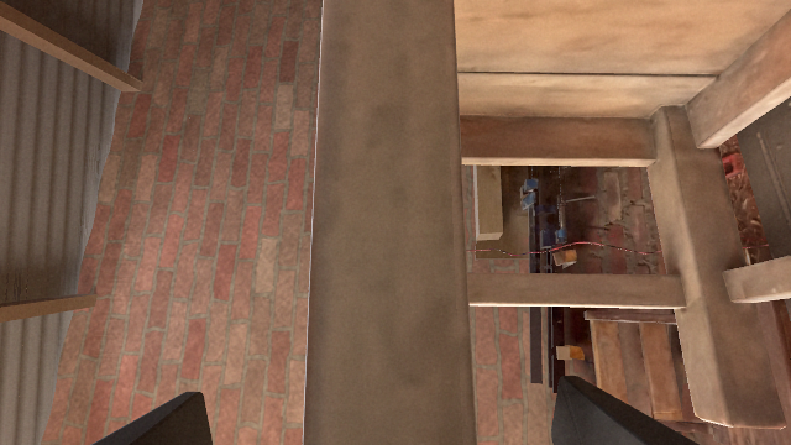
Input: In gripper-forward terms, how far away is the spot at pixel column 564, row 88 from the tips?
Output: Approximately 0.275 m
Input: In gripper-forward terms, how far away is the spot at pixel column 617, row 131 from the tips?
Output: Approximately 0.303 m
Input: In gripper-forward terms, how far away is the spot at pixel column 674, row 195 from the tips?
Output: Approximately 0.255 m
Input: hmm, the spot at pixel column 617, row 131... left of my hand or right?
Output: Right
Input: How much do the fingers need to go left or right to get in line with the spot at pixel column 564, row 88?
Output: 0.131 m right
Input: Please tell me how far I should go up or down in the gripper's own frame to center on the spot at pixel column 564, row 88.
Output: 0.047 m up
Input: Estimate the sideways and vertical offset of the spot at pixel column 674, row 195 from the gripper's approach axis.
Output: 0.220 m right, then 0.033 m down
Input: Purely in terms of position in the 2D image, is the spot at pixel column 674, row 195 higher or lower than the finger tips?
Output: Higher
